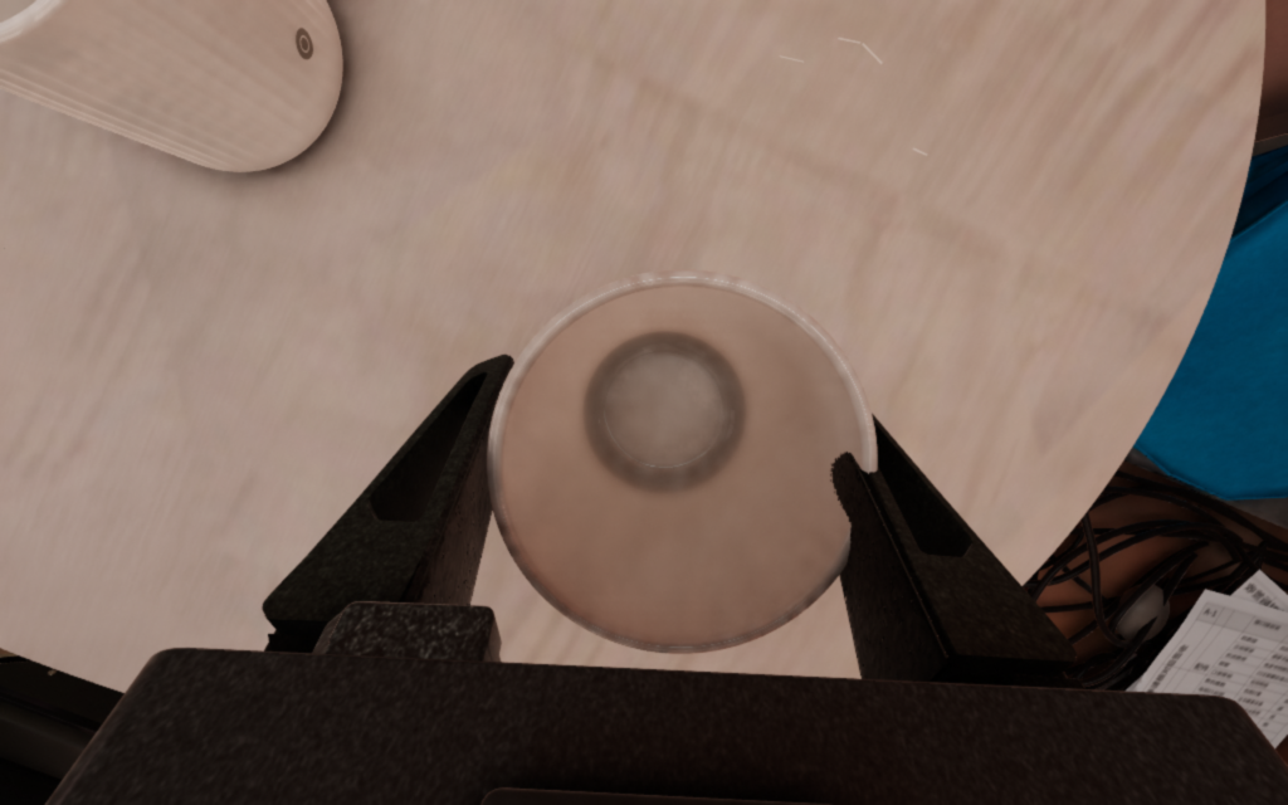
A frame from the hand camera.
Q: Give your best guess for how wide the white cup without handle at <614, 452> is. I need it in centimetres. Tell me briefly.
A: To grasp the white cup without handle at <614, 452>, the gripper must open about 7.2cm.
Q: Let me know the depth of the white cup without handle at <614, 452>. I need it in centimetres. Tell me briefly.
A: The range from the camera to the white cup without handle at <614, 452> is 19.1cm.
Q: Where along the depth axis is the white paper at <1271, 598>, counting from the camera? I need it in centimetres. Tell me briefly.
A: The white paper at <1271, 598> sits 47.1cm from the camera.
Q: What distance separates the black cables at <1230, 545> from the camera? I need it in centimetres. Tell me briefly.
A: Relative to the camera, the black cables at <1230, 545> sits at a depth of 51.0cm.
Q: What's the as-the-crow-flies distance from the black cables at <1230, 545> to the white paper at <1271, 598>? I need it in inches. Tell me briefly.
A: The distance of the black cables at <1230, 545> from the white paper at <1271, 598> is about 2.2in.
